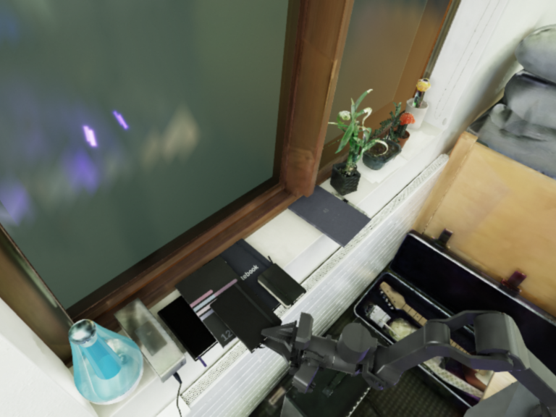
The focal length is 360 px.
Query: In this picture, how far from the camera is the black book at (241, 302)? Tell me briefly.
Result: Roughly 82.3 centimetres from the viewpoint.
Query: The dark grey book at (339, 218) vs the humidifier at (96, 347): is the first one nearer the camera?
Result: no
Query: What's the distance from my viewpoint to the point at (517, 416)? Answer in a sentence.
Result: It's 75.4 centimetres away.
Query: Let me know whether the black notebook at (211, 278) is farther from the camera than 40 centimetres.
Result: yes
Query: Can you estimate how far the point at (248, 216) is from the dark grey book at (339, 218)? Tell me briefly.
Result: approx 26.8 centimetres
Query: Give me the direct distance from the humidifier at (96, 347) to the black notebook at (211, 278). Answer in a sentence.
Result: I get 32.5 centimetres.
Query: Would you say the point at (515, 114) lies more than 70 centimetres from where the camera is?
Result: yes
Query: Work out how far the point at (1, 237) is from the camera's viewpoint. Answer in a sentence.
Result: It's about 48.4 centimetres away.
